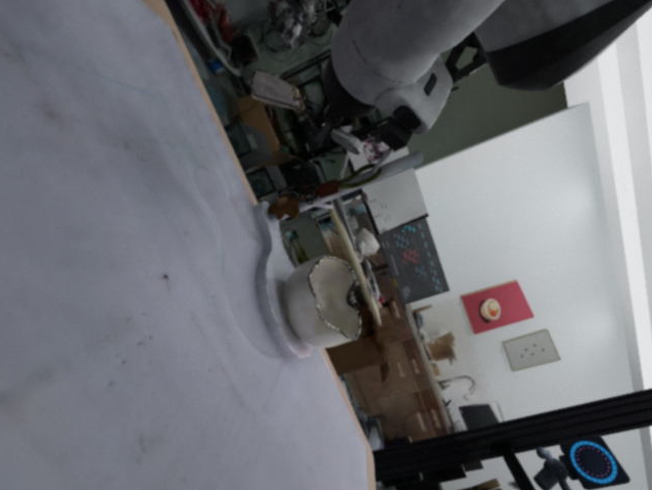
What distance separates the green cord keychain located at (286, 207) from the camera? Use centimetres.
44.6 cm
What distance separates pixel (133, 403) from the camera? Use centimetres.
16.7 cm
What distance separates the white key stand located at (266, 272) from the camera? Use centimetres.
37.3 cm
What distance separates pixel (252, 319) from the camera? Use centimetres.
33.0 cm
What distance separates the white car key fob located at (265, 85) from the camera? Use centimetres.
42.9 cm
